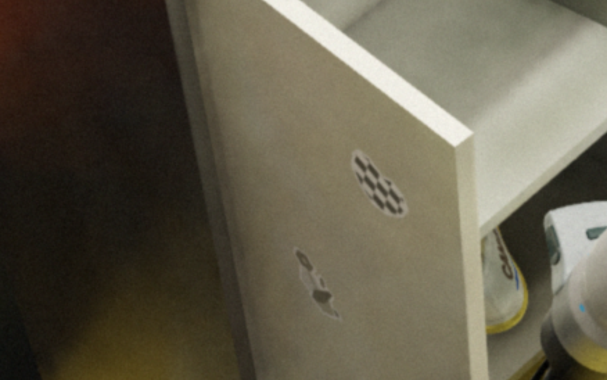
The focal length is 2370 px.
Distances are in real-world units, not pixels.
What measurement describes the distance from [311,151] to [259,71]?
59 millimetres

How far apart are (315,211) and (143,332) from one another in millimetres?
386

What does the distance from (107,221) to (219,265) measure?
0.148 metres

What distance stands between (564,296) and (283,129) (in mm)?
355

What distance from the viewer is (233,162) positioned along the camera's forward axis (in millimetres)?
1571

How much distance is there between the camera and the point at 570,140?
2.000 meters

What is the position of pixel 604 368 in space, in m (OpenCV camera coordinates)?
(0.222, 0.131, 1.748)

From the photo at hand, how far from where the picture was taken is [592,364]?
174.7 cm

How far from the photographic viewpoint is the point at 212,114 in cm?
154.8

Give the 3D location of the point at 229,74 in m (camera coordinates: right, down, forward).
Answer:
(-0.046, -0.072, 1.484)

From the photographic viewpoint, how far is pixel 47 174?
179.6cm

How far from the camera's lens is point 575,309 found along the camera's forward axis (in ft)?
5.628

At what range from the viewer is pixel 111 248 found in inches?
70.57

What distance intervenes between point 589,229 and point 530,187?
211mm

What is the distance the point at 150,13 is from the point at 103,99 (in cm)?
16.4

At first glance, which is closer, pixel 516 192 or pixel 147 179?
pixel 147 179

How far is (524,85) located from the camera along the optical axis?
6.767 feet

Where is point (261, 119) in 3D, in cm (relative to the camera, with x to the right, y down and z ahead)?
(-2.7, -4.4, 148.8)

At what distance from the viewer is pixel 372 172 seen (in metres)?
1.403
